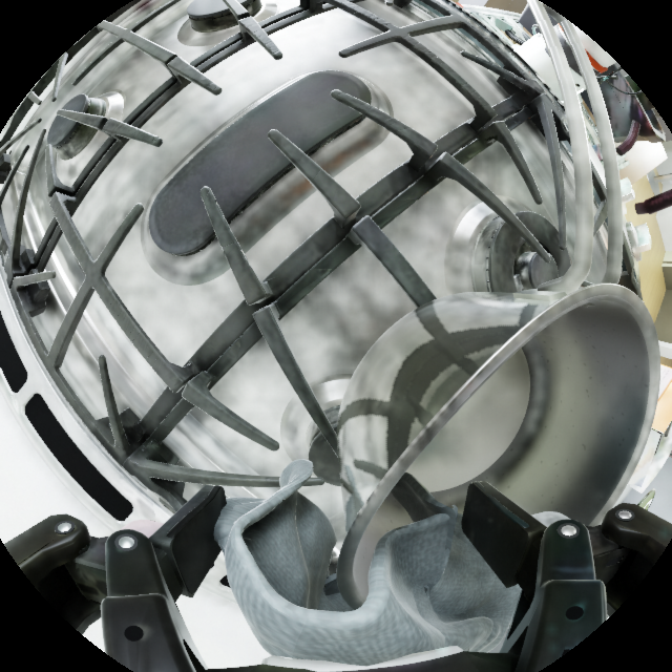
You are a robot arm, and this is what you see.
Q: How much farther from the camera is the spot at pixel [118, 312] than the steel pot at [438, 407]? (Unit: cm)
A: Depth difference is 8.1 cm.
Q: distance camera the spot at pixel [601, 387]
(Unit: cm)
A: Maybe 10.3 cm.
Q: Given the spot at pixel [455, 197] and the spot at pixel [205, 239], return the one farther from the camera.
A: The spot at pixel [455, 197] is deeper.
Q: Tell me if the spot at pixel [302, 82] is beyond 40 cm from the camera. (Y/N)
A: N
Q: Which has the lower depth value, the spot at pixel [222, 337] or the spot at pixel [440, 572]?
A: The spot at pixel [440, 572], by the look of it.
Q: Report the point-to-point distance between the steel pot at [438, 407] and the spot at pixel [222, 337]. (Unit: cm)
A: My estimate is 15.5 cm.
